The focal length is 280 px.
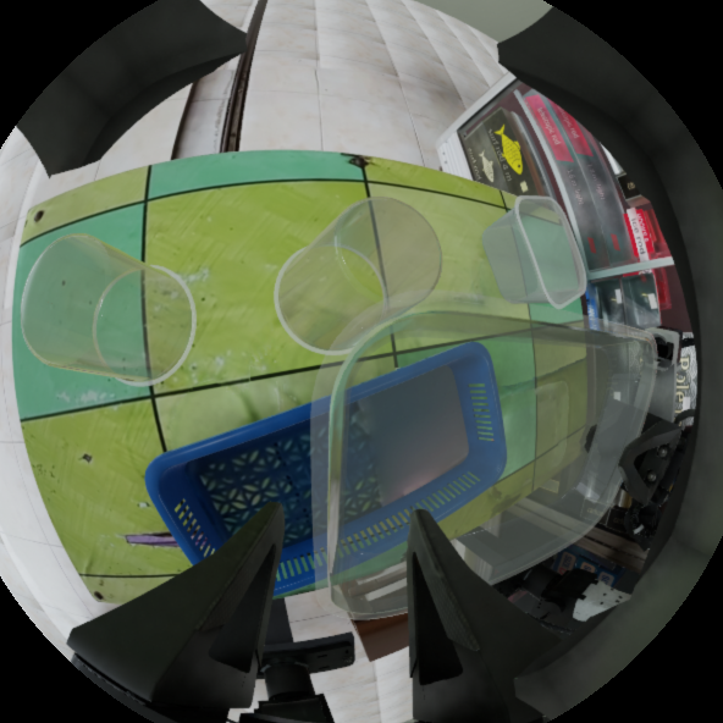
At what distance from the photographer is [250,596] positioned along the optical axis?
0.206 feet

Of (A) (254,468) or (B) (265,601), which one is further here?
(A) (254,468)

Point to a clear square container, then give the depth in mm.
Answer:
(536, 239), 339 mm

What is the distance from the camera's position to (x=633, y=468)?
118 mm

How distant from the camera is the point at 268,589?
6.6 centimetres

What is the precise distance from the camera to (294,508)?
23.8 centimetres

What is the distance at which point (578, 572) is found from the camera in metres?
0.29

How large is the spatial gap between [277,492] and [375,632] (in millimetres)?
644

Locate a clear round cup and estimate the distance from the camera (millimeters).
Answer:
(131, 314), 114 millimeters

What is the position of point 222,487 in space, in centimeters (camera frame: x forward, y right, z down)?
(21.5, -12.3, 11.4)

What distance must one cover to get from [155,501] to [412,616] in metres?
0.20

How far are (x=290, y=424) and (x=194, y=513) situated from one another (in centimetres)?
12.9

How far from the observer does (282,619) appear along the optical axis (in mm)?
296

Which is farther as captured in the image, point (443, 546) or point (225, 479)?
point (225, 479)

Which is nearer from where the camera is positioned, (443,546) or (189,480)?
(443,546)

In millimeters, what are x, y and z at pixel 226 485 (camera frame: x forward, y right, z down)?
(216, -120, 111)

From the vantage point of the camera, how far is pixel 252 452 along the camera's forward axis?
0.740ft

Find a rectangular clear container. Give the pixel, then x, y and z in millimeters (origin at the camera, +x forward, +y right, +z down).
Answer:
(393,428), at (112, 13, 27)

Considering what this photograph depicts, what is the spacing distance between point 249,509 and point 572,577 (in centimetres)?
52.2

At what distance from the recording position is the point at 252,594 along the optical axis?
0.208ft
